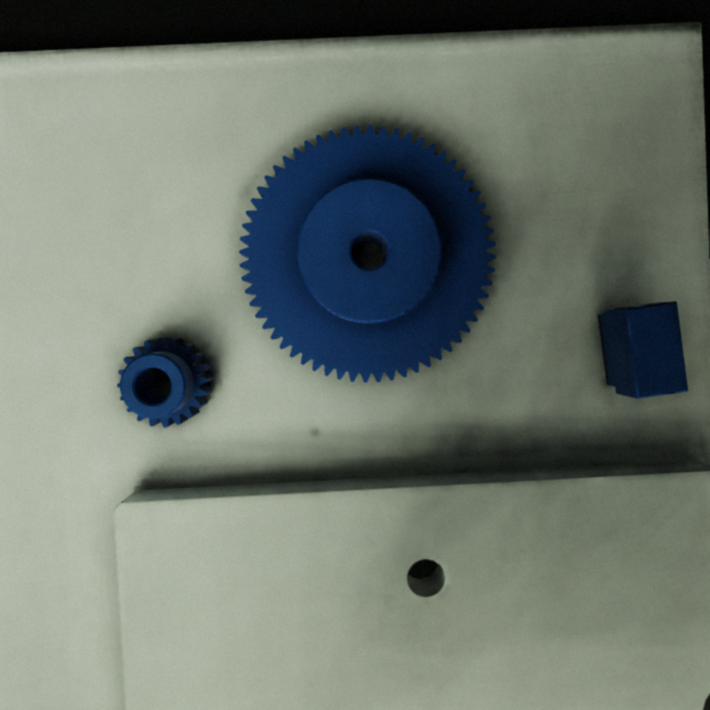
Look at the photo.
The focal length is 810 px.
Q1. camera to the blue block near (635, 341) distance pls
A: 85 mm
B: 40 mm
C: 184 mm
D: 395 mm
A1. C

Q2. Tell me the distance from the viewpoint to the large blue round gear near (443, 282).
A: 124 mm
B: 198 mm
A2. B

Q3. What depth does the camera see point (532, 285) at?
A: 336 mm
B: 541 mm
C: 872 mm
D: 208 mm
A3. D

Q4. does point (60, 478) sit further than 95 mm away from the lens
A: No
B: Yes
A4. B

